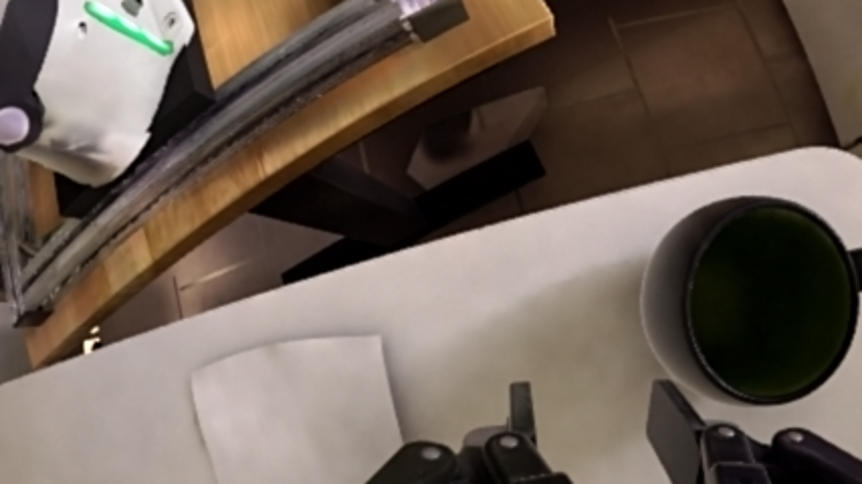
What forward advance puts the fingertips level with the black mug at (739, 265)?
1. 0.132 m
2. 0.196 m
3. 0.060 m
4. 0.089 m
1

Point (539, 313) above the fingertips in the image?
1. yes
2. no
1

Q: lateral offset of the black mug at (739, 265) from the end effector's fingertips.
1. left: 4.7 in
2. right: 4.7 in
2

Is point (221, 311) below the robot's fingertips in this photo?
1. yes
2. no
2

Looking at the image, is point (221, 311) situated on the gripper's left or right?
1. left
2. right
1

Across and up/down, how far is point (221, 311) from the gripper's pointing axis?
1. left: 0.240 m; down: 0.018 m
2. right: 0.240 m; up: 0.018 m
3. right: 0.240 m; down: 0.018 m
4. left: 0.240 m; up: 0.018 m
1

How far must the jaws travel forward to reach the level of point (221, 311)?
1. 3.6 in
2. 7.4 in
2

